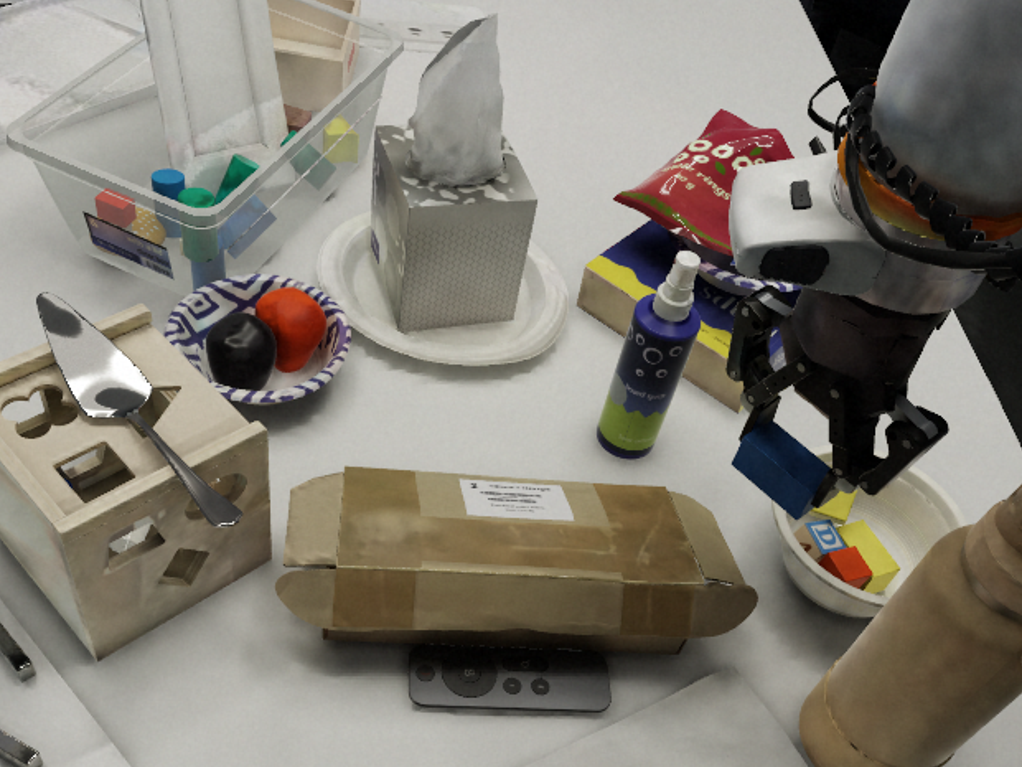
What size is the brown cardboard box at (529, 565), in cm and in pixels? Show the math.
Real size ≈ 31.3 cm
Edges: (283, 549), (743, 579)
Size in pixels = sqrt((743 - 283)^2 + (579 - 549)^2) = 461 px
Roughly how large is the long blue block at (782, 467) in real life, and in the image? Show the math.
Real size ≈ 5.9 cm
Edges: (743, 435), (814, 494)
Size in pixels = sqrt((814 - 743)^2 + (494 - 435)^2) = 92 px
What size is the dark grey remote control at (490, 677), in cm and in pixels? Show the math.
Real size ≈ 14.1 cm
Edges: (409, 674), (609, 683)
Size in pixels = sqrt((609 - 409)^2 + (683 - 674)^2) = 200 px
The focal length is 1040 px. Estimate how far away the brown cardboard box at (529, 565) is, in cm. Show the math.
Depth = focal length * real size / size in pixels = 1040 * 31.3 / 461 = 70.6 cm
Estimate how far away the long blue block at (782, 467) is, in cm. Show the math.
Depth = focal length * real size / size in pixels = 1040 * 5.9 / 92 = 66.7 cm
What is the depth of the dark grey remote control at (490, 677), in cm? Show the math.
Depth = focal length * real size / size in pixels = 1040 * 14.1 / 200 = 73.3 cm
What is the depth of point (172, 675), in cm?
69.6
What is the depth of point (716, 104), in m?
1.242
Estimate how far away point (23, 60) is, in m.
1.076
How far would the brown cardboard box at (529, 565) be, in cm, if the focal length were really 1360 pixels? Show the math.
Depth = focal length * real size / size in pixels = 1360 * 31.3 / 461 = 92.3 cm
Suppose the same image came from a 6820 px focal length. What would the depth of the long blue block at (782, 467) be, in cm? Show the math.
Depth = focal length * real size / size in pixels = 6820 * 5.9 / 92 = 437.4 cm
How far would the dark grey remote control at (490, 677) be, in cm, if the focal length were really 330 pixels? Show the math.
Depth = focal length * real size / size in pixels = 330 * 14.1 / 200 = 23.3 cm
